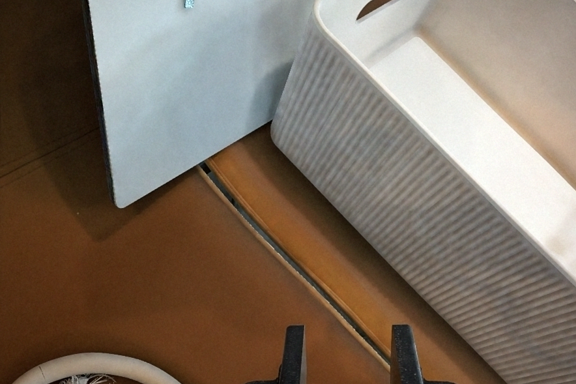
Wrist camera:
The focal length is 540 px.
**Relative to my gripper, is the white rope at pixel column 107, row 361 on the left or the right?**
Left, as far as I can tell.

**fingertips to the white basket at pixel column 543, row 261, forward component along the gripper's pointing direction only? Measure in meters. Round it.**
Approximately 0.18 meters.

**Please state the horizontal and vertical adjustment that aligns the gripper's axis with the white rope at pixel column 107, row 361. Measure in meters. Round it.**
To center the white rope at pixel column 107, row 361 on the tool axis, the gripper moves 0.16 meters left and 0.11 meters down.

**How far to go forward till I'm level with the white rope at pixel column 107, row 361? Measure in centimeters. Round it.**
Roughly 15 centimeters.

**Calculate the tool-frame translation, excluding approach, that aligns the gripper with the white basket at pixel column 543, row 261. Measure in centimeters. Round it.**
The gripper should go 14 centimeters right and 5 centimeters down.

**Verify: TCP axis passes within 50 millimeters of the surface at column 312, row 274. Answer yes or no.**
No.

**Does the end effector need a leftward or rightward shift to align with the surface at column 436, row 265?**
Right!

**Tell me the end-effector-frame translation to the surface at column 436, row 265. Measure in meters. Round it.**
The TCP reaches the surface at column 436, row 265 after a tool-frame translation of 0.08 meters right, 0.09 meters down and 0.24 meters forward.

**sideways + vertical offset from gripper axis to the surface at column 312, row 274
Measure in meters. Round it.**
Aligning the claw with the surface at column 312, row 274 in the gripper's own frame takes 0.02 meters left and 0.10 meters down.

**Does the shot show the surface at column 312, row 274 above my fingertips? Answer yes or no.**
Yes.

